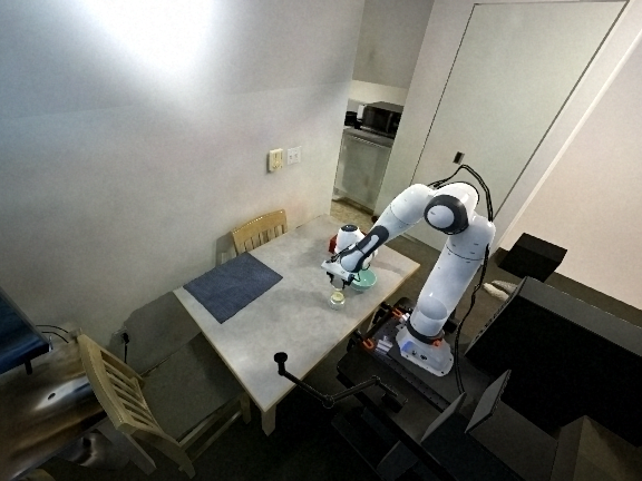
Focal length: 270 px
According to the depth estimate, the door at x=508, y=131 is 237.6 centimeters from the camera.
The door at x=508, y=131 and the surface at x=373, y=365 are 218.2 centimeters apart.
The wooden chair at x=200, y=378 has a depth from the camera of 126.6 centimeters.
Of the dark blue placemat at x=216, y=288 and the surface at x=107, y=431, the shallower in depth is the surface at x=107, y=431.
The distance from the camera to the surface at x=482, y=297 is 268.6 centimeters.
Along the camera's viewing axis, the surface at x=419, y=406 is 109.1 centimeters out.
